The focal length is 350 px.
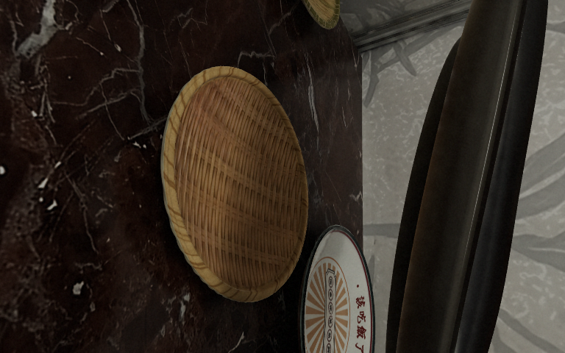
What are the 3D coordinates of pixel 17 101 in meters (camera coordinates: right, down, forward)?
(-0.122, -0.034, 0.163)

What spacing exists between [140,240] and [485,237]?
189mm

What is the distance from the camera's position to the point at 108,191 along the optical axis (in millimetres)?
195

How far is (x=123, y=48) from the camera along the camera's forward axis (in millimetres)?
216

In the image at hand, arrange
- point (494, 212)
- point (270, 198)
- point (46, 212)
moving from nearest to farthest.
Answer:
point (46, 212) < point (494, 212) < point (270, 198)

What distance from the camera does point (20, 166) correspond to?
16.0 centimetres

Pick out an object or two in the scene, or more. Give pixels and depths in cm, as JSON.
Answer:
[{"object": "white plate", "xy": [337, 329], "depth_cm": 40.6}, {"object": "woven round plate", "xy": [215, 133], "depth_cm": 26.4}]

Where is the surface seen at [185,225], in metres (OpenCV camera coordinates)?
(-0.058, 0.030, 0.213)

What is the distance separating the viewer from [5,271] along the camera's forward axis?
15.0 centimetres

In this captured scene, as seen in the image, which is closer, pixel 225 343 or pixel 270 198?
pixel 225 343

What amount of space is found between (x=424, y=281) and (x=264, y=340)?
0.864 feet

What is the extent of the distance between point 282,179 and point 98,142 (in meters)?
0.173

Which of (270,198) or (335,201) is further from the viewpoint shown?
(335,201)

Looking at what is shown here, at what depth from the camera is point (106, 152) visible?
0.197 metres

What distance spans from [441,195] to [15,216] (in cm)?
17.3

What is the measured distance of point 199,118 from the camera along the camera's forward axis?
0.244 m

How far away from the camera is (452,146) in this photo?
6.4 centimetres

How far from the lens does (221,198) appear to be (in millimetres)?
261
